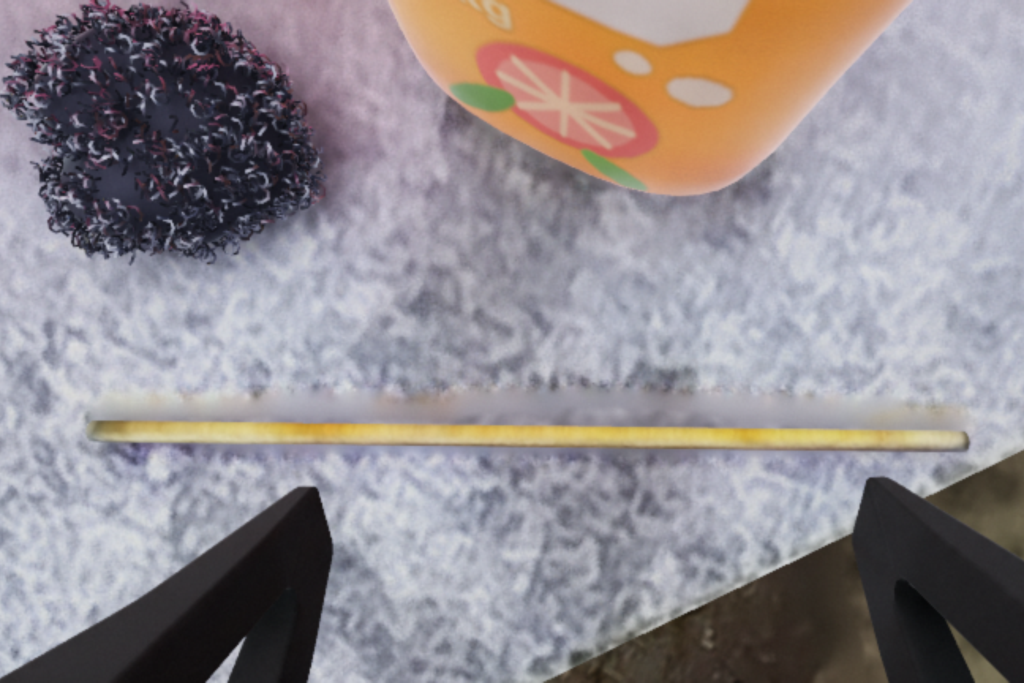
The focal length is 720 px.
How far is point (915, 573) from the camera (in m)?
0.093
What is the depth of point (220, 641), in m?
0.081
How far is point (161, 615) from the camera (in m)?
0.074
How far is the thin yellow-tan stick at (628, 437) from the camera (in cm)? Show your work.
Physical span ≈ 23.6 cm
Edge pixels: (85, 431), (970, 441)
Apparent span = √((970 - 85)² + (441 - 431)²) = 885 px
Depth = focal length · physical span / apparent span = 720 · 23.6 / 885 = 19.2 cm
